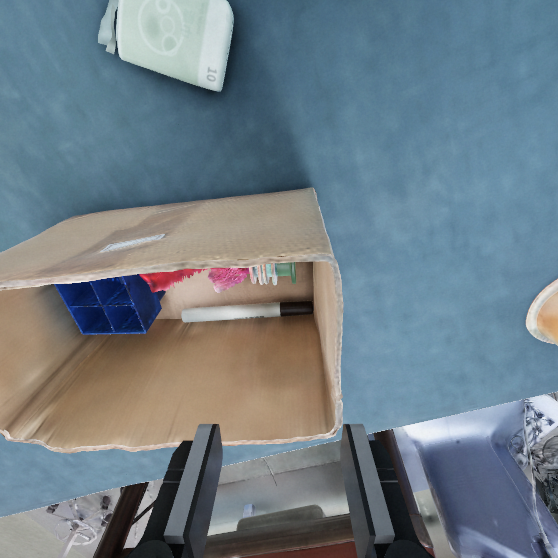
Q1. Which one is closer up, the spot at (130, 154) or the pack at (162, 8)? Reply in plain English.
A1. Of the spot at (130, 154) and the pack at (162, 8), nearest the camera position is the pack at (162, 8).

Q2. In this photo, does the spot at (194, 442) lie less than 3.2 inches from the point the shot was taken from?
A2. no

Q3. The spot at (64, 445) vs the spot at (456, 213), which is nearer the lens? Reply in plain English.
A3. In this photo, of the spot at (64, 445) and the spot at (456, 213), the one closer to the camera is the spot at (64, 445).

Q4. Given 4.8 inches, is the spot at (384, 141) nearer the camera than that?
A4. no

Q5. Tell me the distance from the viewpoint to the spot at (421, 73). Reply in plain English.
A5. The spot at (421, 73) sits 10 inches from the camera.

